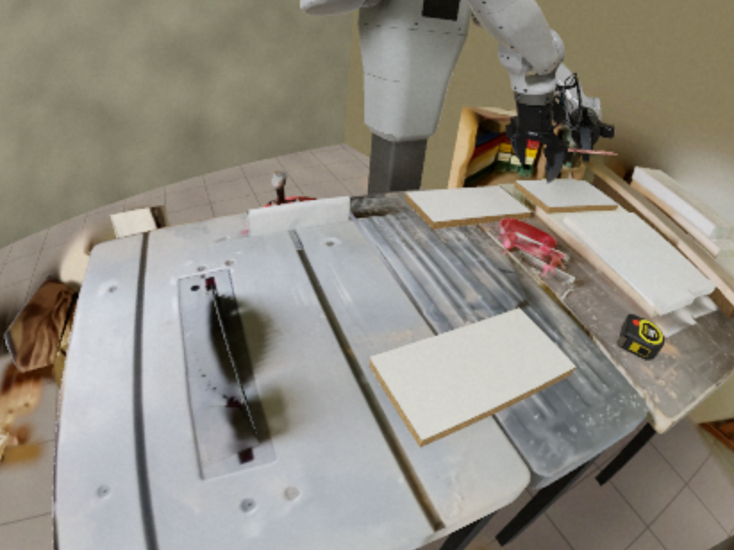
The range offset of the surface at (711, 245) beyond the white board at (479, 384) is 266 millimetres.
Between the surface at (492, 24) and the long brown plank at (729, 291), the one closer to the camera is the surface at (492, 24).
The z-distance from the camera to the surface at (400, 47) is 719 millimetres.
The straight-line distance between the long brown plank at (729, 291) and the white board at (479, 384) is 621 millimetres.
From the viewpoint of this photo, the surface at (425, 68) is 771 millimetres away.
Measured in 3D, the distance from the surface at (554, 54) to the surface at (492, 24) is 133 millimetres.
Measured from the camera, the closer of the surface at (643, 274) and the surface at (425, 108) is the surface at (643, 274).
The distance of the surface at (425, 108) from the surface at (400, 47) is about 157 millimetres.
